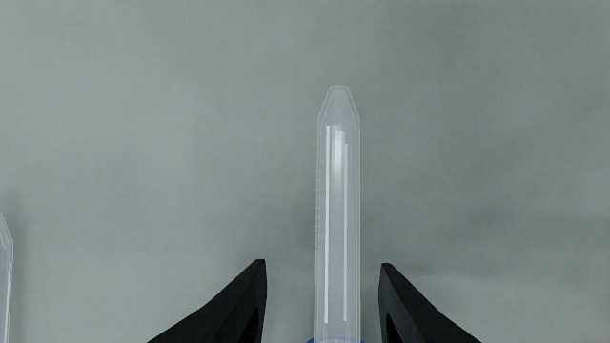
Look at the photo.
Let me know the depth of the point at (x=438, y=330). The depth is 70 mm.
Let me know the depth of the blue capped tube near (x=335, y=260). The depth is 116 mm.
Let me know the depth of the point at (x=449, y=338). The depth is 67 mm.
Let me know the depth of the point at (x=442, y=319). The depth is 74 mm.
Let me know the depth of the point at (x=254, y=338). The depth is 99 mm.
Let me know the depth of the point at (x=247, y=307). The depth is 89 mm.
